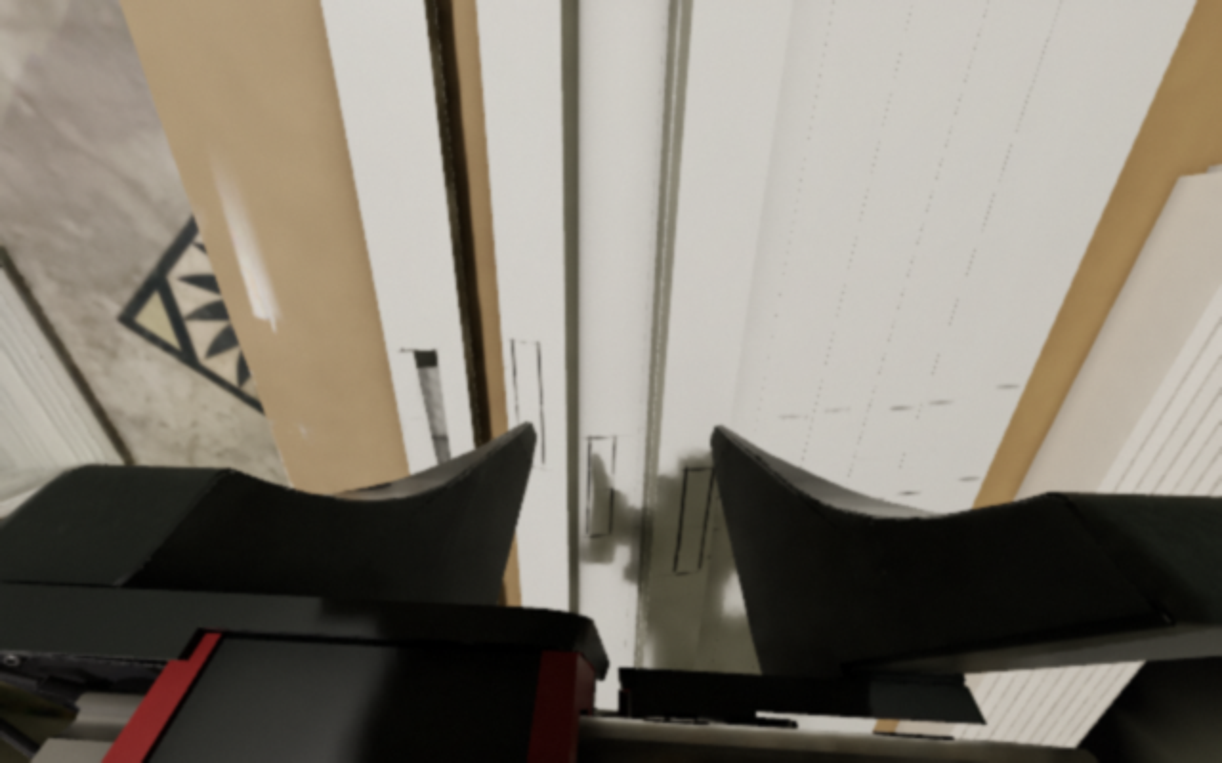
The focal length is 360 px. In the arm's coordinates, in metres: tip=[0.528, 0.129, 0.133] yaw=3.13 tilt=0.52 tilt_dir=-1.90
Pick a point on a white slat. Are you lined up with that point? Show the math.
White slat: pixel (793, 371)
Where the gripper would land: (601, 358)
Gap right in the image ≈ 0.129 m
Gap up in the image ≈ -0.014 m
Image right, in the arm's axes = (cos(yaw), sin(yaw)) = (cos(3.13), sin(3.13)) = (-1.000, 0.012)
Image up, in the arm's axes = (-sin(yaw), cos(yaw)) = (-0.012, -1.000)
Move = gap right × image right + gap up × image up = 0.129 × (-1.000, 0.012) + (-0.014) × (-0.012, -1.000) = (-0.129, 0.016) m
Target = tip + move = (0.528, 0.129) + (-0.129, 0.016) = (0.399, 0.145) m
Length of the move = √((-0.129)² + 0.016²) = 0.130 m
Lined up (within 0.02 m)? 0.130 ≥ 0.02, so no
